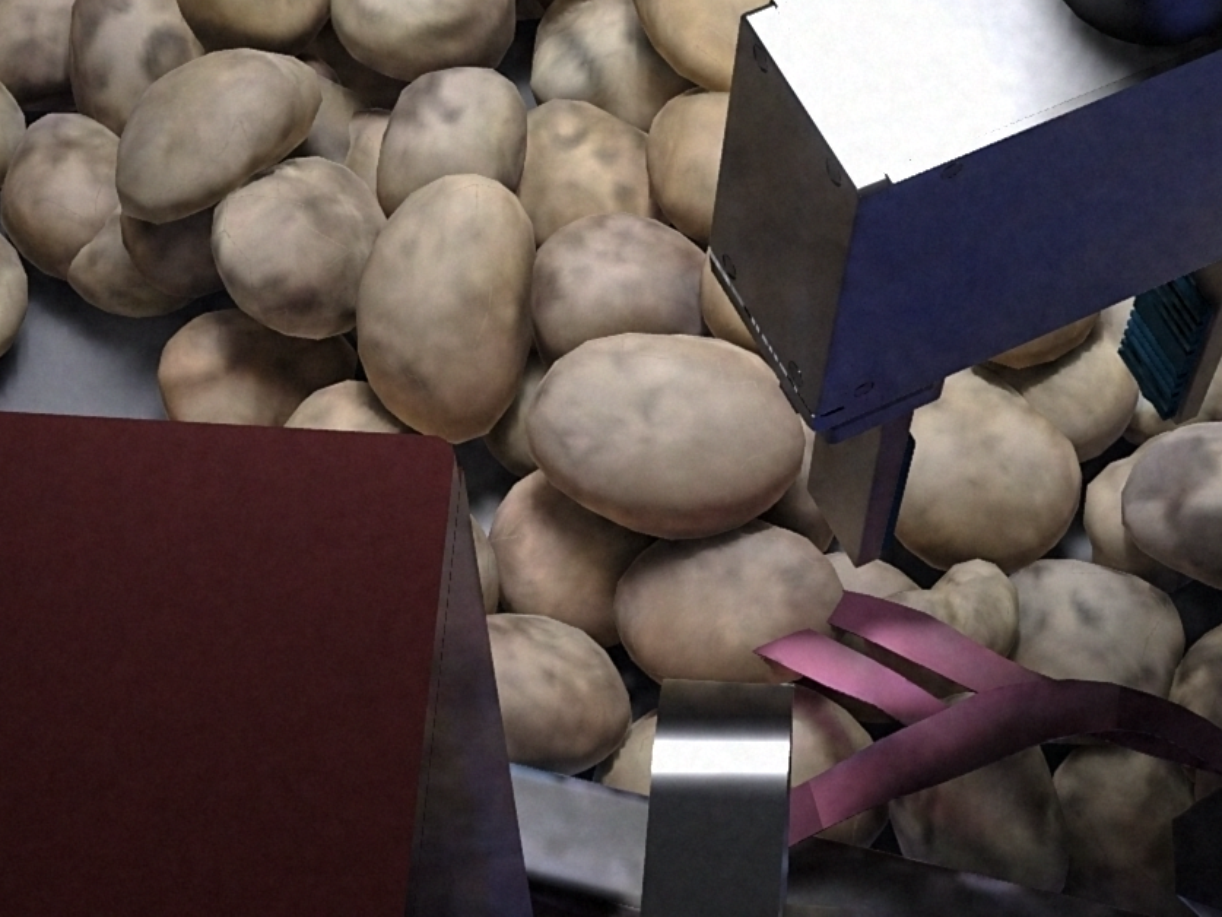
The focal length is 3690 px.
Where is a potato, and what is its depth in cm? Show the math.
Pixel: (250, 130)
Edge pixels: (115, 187), (304, 64)
Apparent size = √((304 − 115)² + (187 − 64)²) = 225 px
Actual size ≈ 5.5 cm
Depth = focal length × actual size ÷ apparent size = 3690 × 5.5 ÷ 225 = 90.2 cm
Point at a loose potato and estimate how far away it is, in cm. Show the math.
Pixel: (640, 413)
Edge pixels: (525, 432), (805, 441)
Apparent size = √((805 − 525)² + (441 − 432)²) = 280 px
Actual size ≈ 6.7 cm
Depth = focal length × actual size ÷ apparent size = 3690 × 6.7 ÷ 280 = 88.3 cm
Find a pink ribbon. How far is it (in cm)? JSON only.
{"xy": [897, 632], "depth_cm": 86.4}
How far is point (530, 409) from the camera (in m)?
0.883
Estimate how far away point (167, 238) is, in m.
0.928
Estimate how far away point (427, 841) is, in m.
0.398
